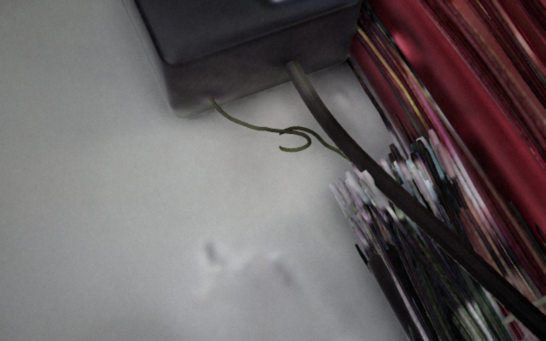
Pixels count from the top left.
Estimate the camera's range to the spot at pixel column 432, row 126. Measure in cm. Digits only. 21.8
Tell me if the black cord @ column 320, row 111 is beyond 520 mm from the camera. No
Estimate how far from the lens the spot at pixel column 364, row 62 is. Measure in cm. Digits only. 24.0
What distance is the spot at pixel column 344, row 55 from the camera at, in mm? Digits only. 249
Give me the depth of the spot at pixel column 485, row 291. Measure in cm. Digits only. 19.9
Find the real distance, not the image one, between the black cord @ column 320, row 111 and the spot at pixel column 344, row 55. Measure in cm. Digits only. 4.0
